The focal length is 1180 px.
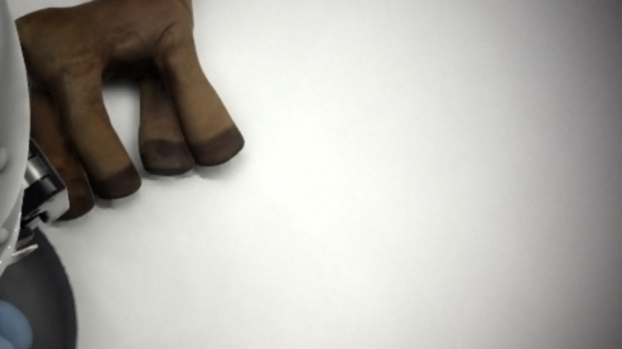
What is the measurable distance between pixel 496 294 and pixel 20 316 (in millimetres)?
304

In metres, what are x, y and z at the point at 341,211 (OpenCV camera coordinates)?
(0.019, 0.023, 0.743)

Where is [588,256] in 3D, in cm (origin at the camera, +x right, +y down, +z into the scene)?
(18.0, 5.3, 77.8)

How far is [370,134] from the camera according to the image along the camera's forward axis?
30.00 inches

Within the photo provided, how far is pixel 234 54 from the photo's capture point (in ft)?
2.47

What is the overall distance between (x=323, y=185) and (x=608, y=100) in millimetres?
213

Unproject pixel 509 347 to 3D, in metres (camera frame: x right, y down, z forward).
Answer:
(0.124, 0.108, 0.748)

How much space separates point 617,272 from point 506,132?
116 millimetres

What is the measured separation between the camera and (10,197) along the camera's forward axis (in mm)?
307

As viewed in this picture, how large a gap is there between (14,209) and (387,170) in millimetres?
424

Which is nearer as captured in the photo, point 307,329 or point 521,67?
point 307,329

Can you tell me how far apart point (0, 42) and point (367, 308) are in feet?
1.64

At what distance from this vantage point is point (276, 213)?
73.2 centimetres

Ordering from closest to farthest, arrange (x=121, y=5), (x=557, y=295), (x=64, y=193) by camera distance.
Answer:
(x=64, y=193), (x=121, y=5), (x=557, y=295)

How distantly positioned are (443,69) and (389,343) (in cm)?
18.7

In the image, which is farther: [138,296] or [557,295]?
[557,295]

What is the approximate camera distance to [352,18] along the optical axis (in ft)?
2.56

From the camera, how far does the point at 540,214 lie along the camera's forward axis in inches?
30.60

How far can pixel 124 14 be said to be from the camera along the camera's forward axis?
0.69m

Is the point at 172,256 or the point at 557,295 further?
the point at 557,295

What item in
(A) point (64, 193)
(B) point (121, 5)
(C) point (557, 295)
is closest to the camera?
(A) point (64, 193)

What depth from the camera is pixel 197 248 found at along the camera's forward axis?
2.341ft

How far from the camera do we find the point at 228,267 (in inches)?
28.17
